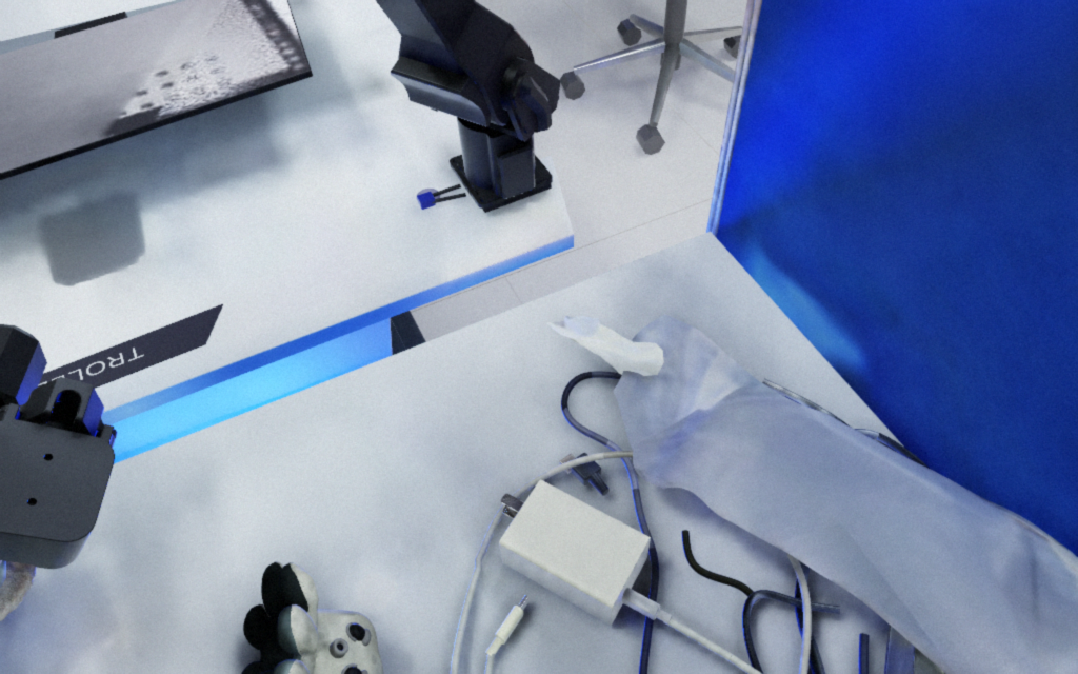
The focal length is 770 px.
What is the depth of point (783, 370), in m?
0.496
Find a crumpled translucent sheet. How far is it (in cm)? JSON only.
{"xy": [842, 482], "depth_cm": 37.4}
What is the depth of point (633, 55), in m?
1.843
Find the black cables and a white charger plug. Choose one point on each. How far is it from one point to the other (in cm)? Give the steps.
Black cables: at (653, 559), depth ≈ 41.6 cm
White charger plug: at (540, 547), depth ≈ 39.7 cm
Difference in the image plane ≈ 6.2 cm
Depth difference = 41.6 - 39.7 = 1.9 cm
Straight-line distance = sqrt(difference in the image plane^2 + depth difference^2) = sqrt(6.2^2 + 1.9^2) = 6.5 cm
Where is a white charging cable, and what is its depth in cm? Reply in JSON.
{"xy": [651, 611], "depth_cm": 38.4}
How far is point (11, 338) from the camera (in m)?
0.364
